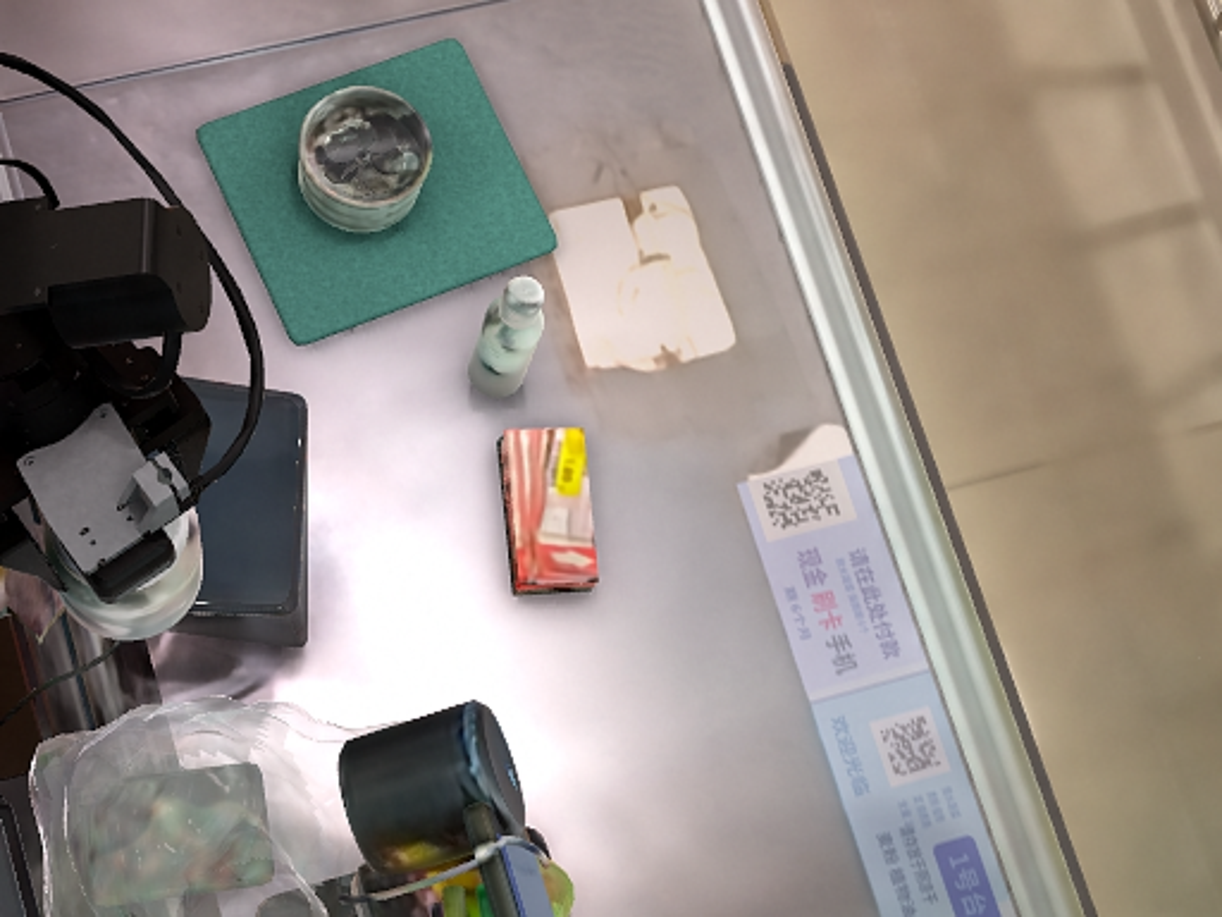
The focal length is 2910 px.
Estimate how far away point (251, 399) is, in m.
1.355
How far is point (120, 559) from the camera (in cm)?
132.5
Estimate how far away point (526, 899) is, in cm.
142.9
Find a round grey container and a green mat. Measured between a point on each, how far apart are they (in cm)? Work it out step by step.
Round grey container: at (354, 127), depth ≈ 180.7 cm
Green mat: at (321, 275), depth ≈ 180.5 cm
Offset in the image plane ≈ 9.4 cm
Depth offset = 180.7 − 180.5 = 0.2 cm
Total distance = √(offset in the image plane² + depth offset²) = √(9.4² + 0.2²) = 9.4 cm
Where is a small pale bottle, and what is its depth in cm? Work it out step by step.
Location: (511, 347)
Edges: (477, 340), (531, 358)
Span in the image = √((531 − 477)² + (358 − 340)²) = 57 px
True span ≈ 3.5 cm
Depth = focal length × true span ÷ span in the image = 2910 × 3.5 ÷ 57 = 178.7 cm
